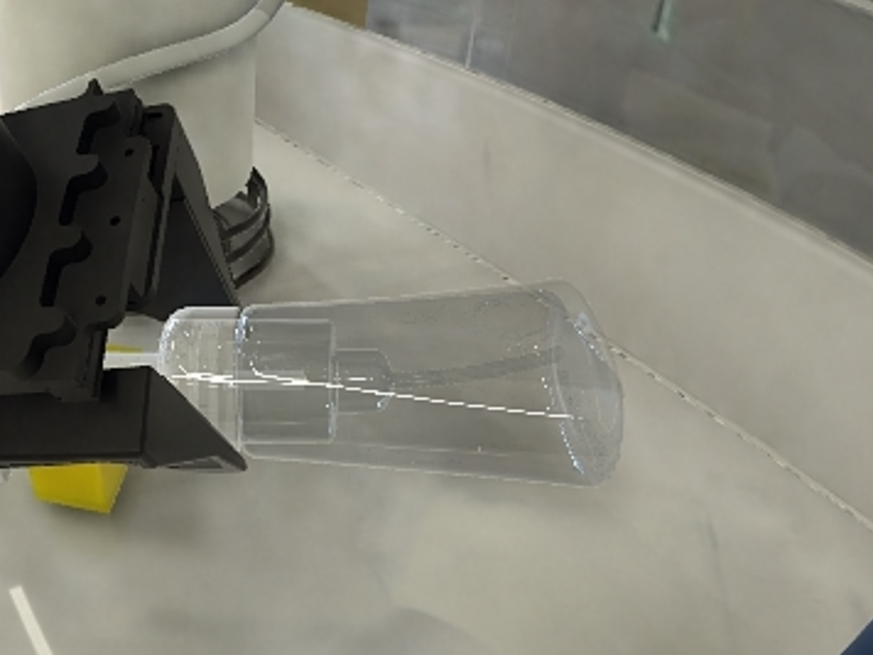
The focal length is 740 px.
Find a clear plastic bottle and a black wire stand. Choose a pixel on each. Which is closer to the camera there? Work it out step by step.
Clear plastic bottle: pixel (491, 413), depth ≈ 19.9 cm
Black wire stand: pixel (256, 192), depth ≈ 45.0 cm
Comparison: 19.9 < 45.0
Answer: clear plastic bottle
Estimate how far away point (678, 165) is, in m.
0.328
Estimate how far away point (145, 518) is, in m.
0.257
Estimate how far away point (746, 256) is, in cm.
31.0
